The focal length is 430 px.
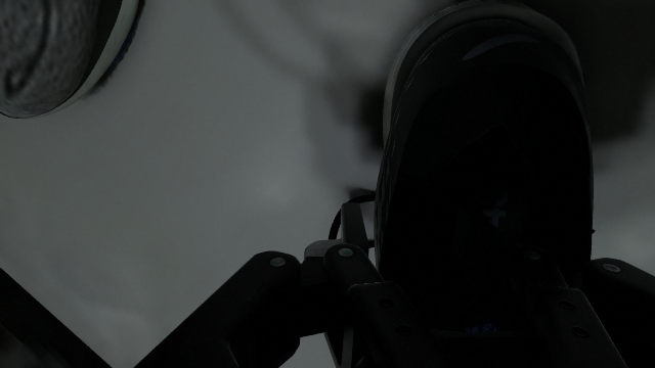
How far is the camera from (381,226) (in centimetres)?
17.0

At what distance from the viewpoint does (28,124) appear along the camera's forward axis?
285 mm

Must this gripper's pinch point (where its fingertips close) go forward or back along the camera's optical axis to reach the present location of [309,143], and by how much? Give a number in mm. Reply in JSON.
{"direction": "forward", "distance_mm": 74}

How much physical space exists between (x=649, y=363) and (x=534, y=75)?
3.17 inches

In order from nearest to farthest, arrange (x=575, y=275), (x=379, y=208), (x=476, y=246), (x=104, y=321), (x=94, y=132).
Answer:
(x=575, y=275) < (x=476, y=246) < (x=379, y=208) < (x=94, y=132) < (x=104, y=321)

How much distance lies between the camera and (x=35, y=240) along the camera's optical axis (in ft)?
1.041

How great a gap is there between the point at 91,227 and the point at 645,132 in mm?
332

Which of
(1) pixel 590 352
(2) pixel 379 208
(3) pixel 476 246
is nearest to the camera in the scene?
(1) pixel 590 352

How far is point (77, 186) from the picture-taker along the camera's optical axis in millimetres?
292

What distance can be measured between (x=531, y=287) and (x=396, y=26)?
0.152 m

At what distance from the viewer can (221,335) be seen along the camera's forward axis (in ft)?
0.281

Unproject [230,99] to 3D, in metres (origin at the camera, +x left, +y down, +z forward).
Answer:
(0.055, -0.048, 0.245)

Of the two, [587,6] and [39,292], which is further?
[39,292]

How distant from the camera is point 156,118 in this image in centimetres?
26.0

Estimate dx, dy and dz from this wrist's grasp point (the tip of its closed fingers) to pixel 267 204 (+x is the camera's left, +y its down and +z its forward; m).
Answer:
(0.067, -0.004, 0.093)

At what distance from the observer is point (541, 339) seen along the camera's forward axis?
0.283ft

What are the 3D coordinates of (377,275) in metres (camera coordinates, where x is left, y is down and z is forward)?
(-0.013, 0.023, 0.108)

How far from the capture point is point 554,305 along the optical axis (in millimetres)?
91

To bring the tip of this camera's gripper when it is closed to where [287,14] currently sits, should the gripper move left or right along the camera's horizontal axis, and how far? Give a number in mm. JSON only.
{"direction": "left", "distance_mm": 51}

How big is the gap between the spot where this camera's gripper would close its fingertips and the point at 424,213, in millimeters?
28

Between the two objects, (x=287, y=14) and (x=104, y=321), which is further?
(x=104, y=321)

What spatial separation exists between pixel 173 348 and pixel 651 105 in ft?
0.722

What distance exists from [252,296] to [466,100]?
0.072m

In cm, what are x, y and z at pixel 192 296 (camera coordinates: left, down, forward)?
(9.3, 7.8, 29.7)

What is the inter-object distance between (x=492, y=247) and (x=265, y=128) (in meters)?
0.152

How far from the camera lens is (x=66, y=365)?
167.5cm
